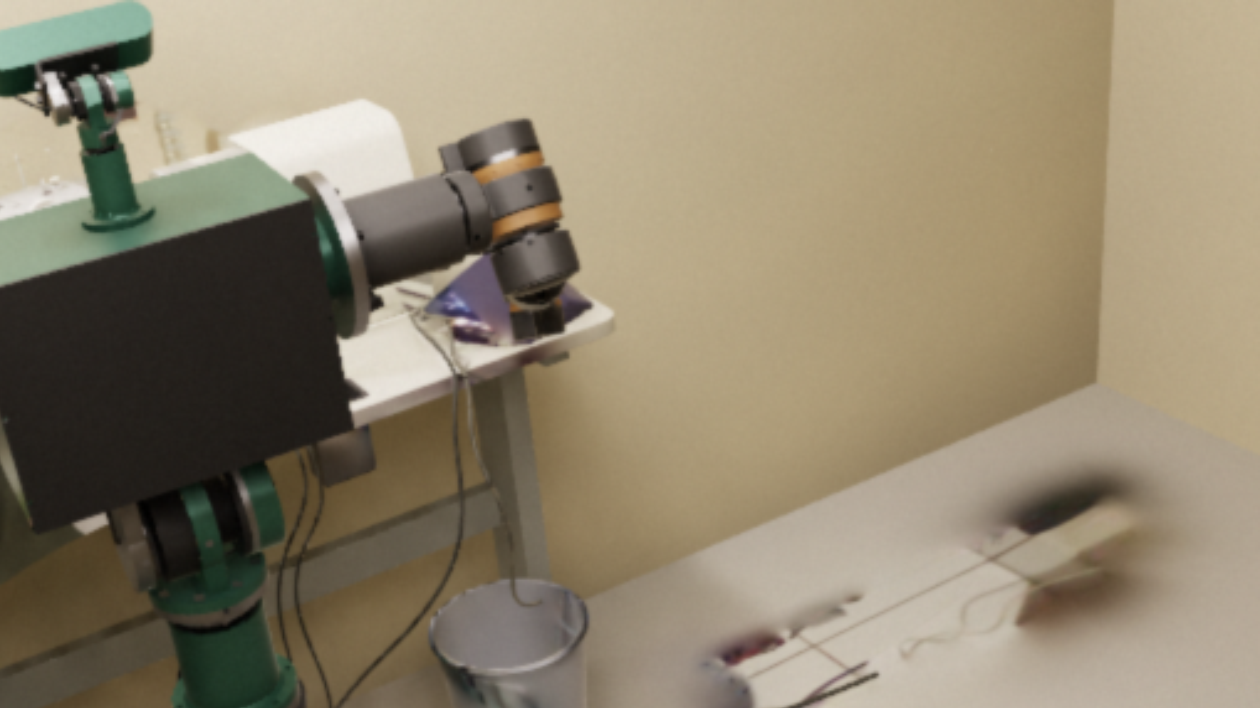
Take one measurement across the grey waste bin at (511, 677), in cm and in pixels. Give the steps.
Actual size ~ 20.2 cm
Opposite edges: (451, 698), (586, 698)
Size in the image = 586 - 451 = 135 px
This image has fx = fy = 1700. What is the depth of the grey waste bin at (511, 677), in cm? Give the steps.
Distance = focal length * actual size / size in the image = 1700 * 20.2 / 135 = 254.4 cm
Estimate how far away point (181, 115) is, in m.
2.393
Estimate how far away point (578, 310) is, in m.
2.345
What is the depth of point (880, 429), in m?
3.280
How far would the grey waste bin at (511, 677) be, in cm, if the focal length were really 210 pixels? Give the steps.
Distance = focal length * actual size / size in the image = 210 * 20.2 / 135 = 31.4 cm
